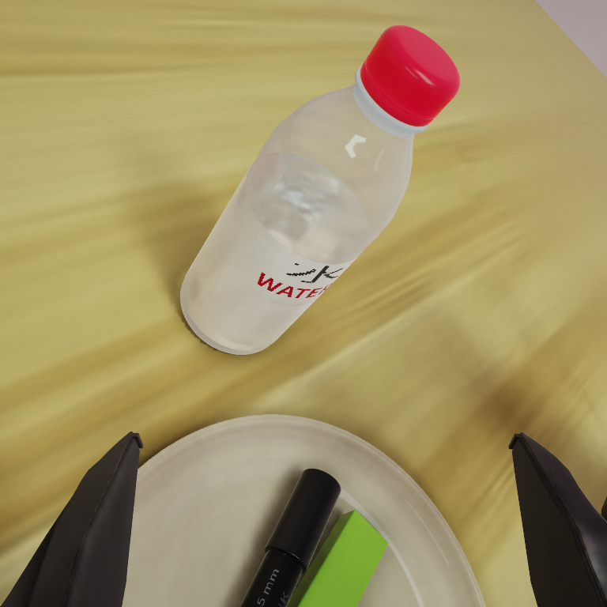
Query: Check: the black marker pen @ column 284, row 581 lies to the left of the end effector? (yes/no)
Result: Yes.
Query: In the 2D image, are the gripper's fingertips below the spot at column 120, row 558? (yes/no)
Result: No.
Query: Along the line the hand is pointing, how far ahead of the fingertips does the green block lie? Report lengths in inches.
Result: Close to 1.0 inches.
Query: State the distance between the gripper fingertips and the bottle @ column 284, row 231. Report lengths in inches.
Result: The bottle @ column 284, row 231 is 4.1 inches away.
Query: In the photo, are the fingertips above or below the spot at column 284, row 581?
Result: The fingertips appear above the spot at column 284, row 581 in the photo.
